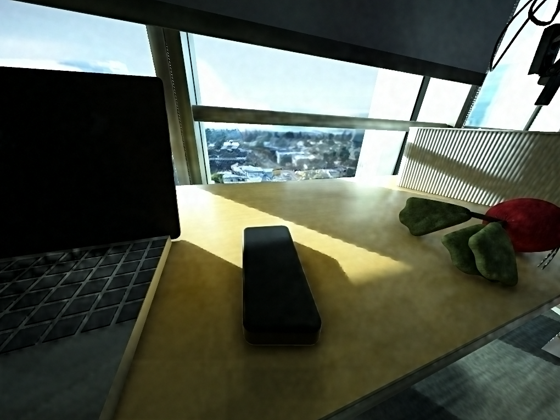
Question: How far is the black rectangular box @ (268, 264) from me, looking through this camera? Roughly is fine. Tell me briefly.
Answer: 18 centimeters.

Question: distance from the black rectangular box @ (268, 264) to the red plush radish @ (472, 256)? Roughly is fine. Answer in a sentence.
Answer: They're about 24 centimeters apart.

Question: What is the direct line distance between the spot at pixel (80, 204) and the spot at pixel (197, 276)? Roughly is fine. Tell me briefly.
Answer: About 17 centimeters.

